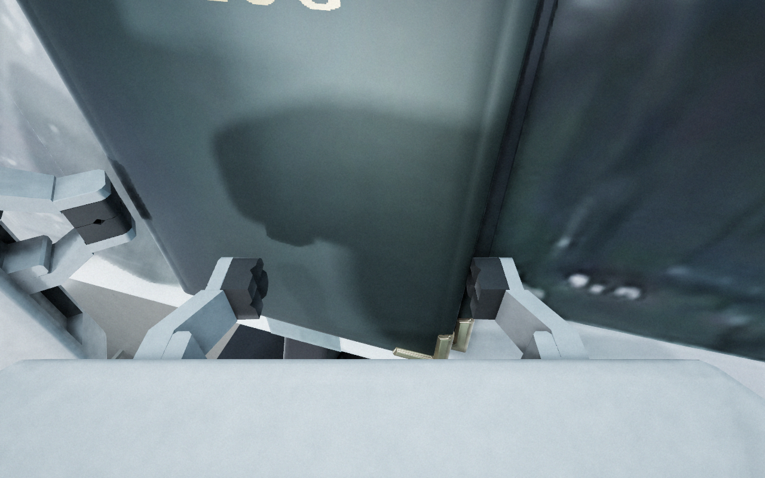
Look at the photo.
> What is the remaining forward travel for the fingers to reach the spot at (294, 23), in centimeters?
0.9 centimeters
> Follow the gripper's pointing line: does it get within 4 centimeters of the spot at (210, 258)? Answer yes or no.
No
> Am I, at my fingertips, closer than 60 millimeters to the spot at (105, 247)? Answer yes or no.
No
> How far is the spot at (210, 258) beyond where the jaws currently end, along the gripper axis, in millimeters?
28 millimeters
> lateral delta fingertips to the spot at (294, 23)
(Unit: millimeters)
17 millimeters left
